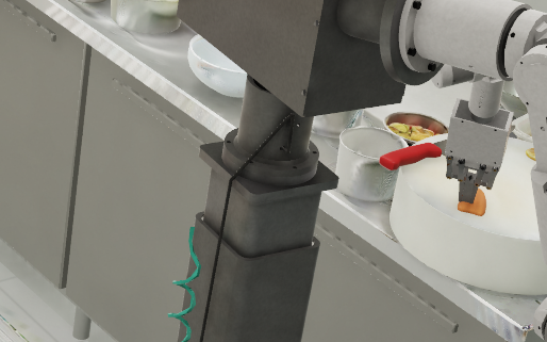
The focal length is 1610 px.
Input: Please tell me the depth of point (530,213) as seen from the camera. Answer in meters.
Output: Around 2.61 metres
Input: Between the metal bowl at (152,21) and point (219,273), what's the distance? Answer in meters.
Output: Around 1.07 metres
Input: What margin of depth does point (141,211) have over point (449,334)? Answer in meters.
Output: Around 0.64 metres
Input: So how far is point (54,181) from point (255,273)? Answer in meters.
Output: Around 1.40 metres
